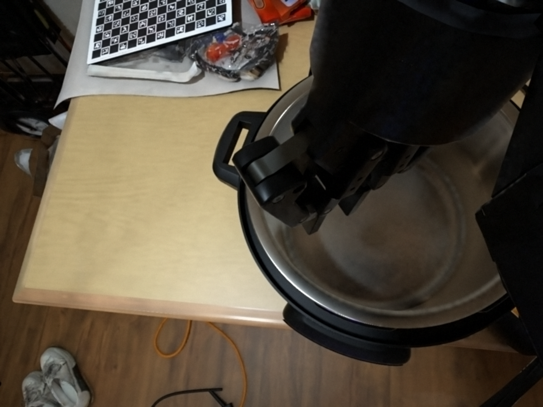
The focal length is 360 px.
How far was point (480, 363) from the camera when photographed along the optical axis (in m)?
1.118

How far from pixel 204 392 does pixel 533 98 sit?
134.5cm

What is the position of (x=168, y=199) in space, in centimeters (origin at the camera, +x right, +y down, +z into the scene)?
(-17.1, -0.7, 59.6)

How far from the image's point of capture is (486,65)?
0.303 feet

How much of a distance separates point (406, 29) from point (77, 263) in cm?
62.2

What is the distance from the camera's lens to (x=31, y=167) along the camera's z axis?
1.608 metres

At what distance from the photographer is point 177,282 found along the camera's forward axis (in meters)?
0.549

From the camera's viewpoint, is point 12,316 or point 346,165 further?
point 12,316

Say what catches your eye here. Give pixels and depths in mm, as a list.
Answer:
- white crescent-shaped scrap (20,161): 953 mm
- white shoe (71,381): 1216 mm
- crumpled plastic packet (221,56): 622 mm

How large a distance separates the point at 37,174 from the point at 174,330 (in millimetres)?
685

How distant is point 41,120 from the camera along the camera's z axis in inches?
58.90

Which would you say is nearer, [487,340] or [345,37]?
[345,37]

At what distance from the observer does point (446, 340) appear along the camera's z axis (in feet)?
0.895

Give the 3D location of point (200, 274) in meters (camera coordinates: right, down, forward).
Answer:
(-0.108, 0.109, 0.548)

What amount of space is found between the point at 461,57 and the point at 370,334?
24.8cm

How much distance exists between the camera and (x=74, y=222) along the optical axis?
0.608 metres

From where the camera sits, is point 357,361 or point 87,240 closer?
point 87,240

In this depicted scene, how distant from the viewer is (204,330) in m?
1.273
